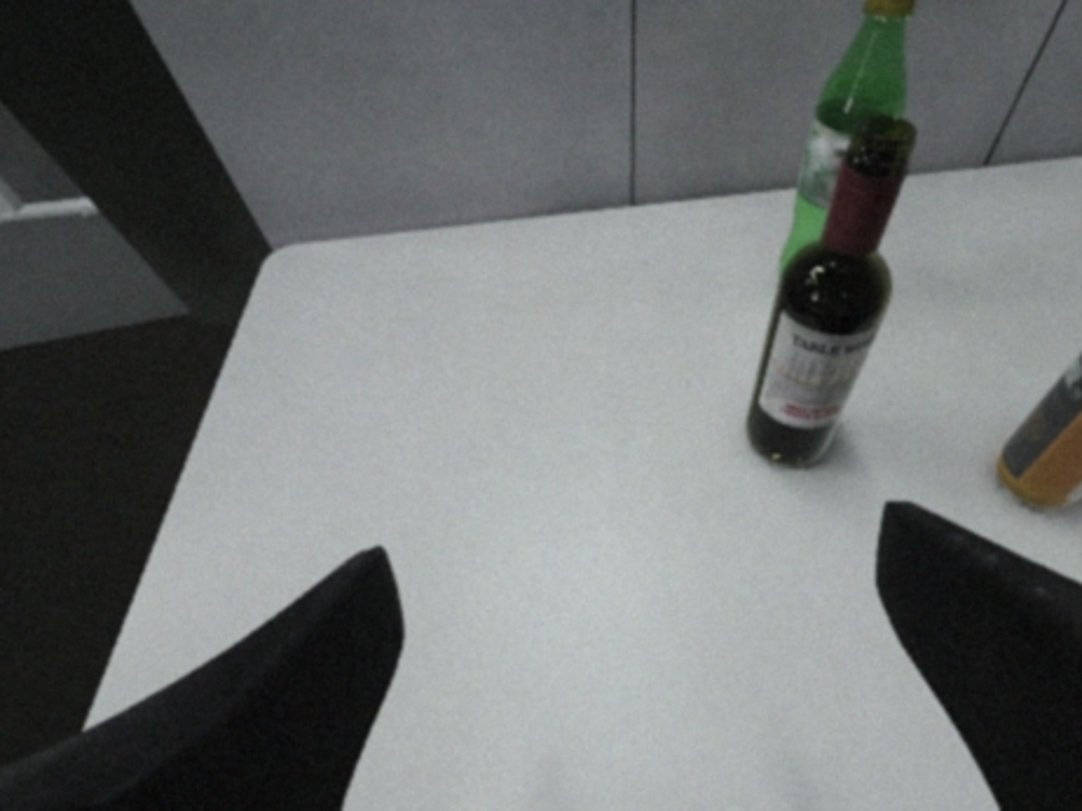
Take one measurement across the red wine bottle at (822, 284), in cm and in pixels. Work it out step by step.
Physical span ≈ 5.9 cm
Endpoints: (784, 269), (887, 310)
Span in pixels = sqrt((887 - 784)^2 + (310 - 269)^2) = 111 px
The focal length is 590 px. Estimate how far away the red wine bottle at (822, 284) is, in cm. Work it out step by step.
Distance = focal length * physical span / span in pixels = 590 * 5.9 / 111 = 31.4 cm
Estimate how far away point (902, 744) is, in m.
0.32
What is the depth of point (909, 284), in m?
0.55
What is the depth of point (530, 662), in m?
0.35
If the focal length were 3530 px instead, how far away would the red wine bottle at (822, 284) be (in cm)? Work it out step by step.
Distance = focal length * physical span / span in pixels = 3530 * 5.9 / 111 = 187.6 cm
